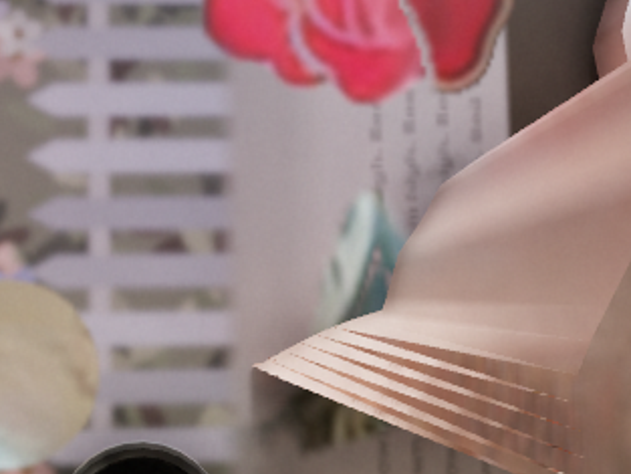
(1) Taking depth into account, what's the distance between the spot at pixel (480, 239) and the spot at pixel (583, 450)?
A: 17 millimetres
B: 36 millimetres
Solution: B: 36 millimetres
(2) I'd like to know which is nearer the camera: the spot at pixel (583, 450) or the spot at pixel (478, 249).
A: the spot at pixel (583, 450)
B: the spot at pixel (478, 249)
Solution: A: the spot at pixel (583, 450)
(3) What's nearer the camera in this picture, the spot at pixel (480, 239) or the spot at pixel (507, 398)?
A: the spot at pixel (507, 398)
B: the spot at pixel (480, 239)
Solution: A: the spot at pixel (507, 398)
